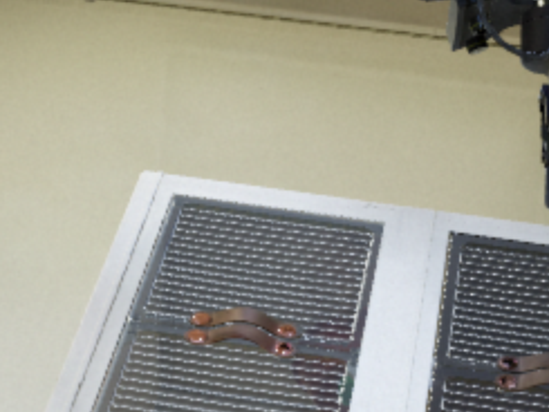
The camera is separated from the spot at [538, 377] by 1.44 m.
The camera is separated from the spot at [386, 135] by 3.15 m.
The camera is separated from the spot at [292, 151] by 3.03 m.
